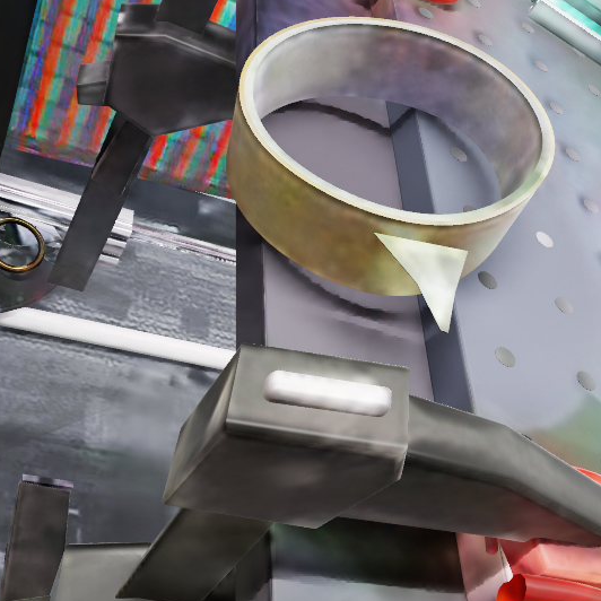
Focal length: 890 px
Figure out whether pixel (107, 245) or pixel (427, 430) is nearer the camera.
pixel (427, 430)
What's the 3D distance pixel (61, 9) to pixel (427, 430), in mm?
1025
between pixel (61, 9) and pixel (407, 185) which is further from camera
pixel (61, 9)
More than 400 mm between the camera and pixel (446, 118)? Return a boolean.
false
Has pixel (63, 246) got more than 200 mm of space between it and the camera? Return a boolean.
true
